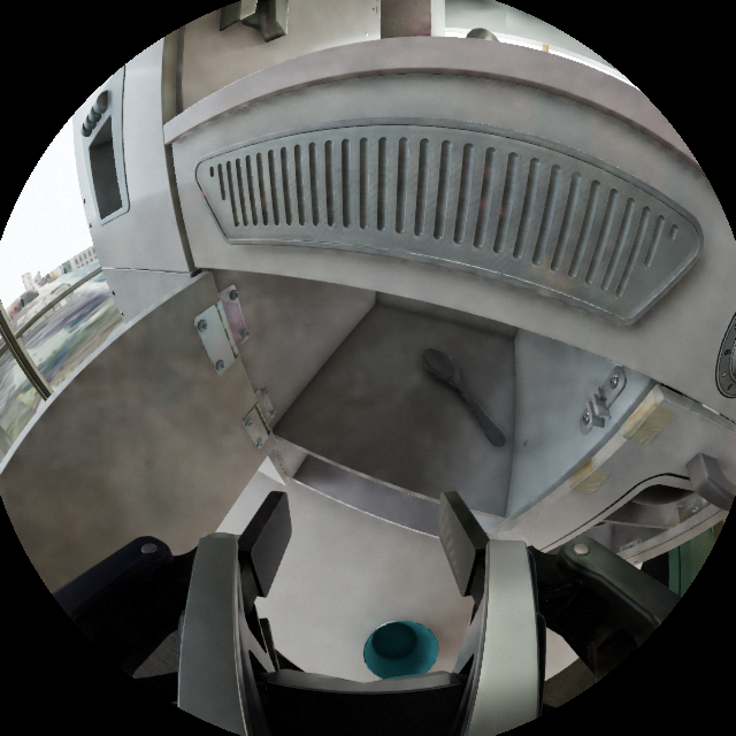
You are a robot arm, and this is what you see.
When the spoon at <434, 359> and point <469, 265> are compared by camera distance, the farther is the spoon at <434, 359>.
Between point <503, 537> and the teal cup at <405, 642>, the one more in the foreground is point <503, 537>.
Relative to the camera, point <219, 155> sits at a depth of 73 mm.
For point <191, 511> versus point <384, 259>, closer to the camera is point <384, 259>.
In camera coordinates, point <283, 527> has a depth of 83 mm.
